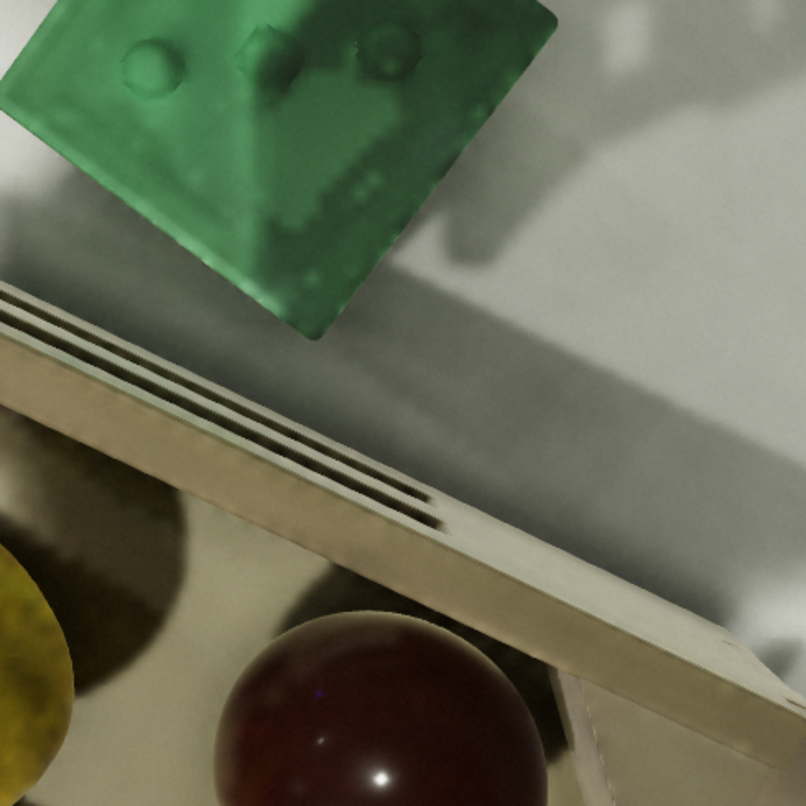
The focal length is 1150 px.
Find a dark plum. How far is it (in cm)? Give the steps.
Position in the image: (323, 780)
Edge pixels: (212, 764), (545, 764)
Size in the image = 545 − 212 = 333 px
Actual size ≈ 5.2 cm
Depth = focal length × actual size / size in the image = 1150 × 5.2 / 333 = 18.0 cm
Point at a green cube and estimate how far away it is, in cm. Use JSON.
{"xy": [245, 60], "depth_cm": 15.1}
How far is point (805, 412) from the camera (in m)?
0.21
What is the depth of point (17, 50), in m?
0.20
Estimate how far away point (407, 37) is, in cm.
15.0
